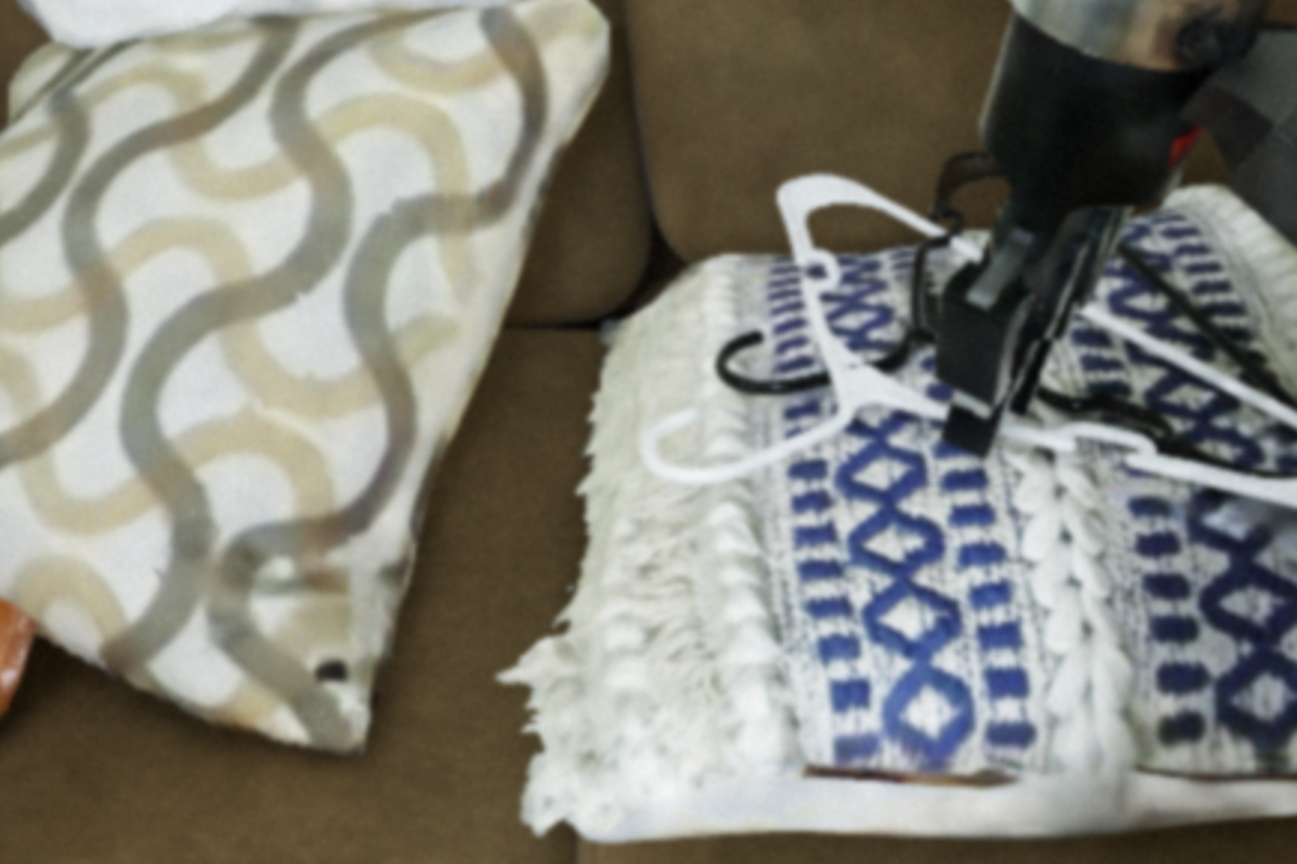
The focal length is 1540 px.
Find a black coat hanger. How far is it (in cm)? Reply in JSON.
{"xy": [918, 333], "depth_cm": 72.8}
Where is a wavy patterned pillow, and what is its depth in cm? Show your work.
Location: (258, 458)
Edges: (56, 645), (283, 15)
Size in pixels = √((283 − 56)² + (645 − 15)²) = 670 px
True size ≈ 37.7 cm
Distance = focal length × true size ÷ size in pixels = 1540 × 37.7 ÷ 670 = 86.7 cm
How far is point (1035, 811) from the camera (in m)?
0.621
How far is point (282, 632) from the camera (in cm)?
78.1
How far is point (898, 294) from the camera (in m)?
0.773
